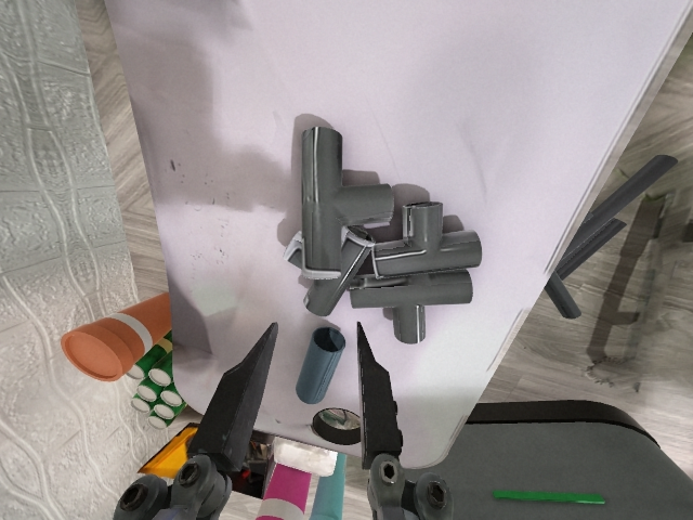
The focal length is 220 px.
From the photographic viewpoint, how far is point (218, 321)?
10.55 inches

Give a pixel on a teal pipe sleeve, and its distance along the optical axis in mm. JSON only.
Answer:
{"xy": [316, 382], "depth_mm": 232}

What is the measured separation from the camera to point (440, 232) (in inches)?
6.67

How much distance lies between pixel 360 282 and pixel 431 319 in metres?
0.09

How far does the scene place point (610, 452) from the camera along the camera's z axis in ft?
1.31

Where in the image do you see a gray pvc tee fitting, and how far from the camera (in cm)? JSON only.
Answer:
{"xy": [409, 291], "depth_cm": 18.6}

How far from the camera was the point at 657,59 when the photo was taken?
0.14 m

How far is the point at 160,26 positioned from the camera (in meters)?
0.17

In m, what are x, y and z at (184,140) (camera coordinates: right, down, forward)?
(-0.144, -0.106, 0.195)

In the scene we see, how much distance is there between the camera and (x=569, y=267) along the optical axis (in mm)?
414

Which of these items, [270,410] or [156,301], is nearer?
[270,410]

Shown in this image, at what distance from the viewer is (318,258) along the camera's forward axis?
0.520ft

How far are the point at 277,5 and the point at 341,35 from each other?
0.05m

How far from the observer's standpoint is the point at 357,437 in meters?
0.32

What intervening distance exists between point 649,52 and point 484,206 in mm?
122

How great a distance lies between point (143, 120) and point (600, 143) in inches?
14.35

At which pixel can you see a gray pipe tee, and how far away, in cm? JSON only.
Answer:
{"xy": [415, 245], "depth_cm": 17.2}

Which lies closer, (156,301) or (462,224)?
(462,224)

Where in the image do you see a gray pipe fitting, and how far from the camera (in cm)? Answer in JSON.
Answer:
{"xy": [332, 208], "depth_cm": 15.8}

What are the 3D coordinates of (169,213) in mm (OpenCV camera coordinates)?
(-180, -47, 224)

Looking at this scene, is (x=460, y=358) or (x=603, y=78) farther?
(x=460, y=358)
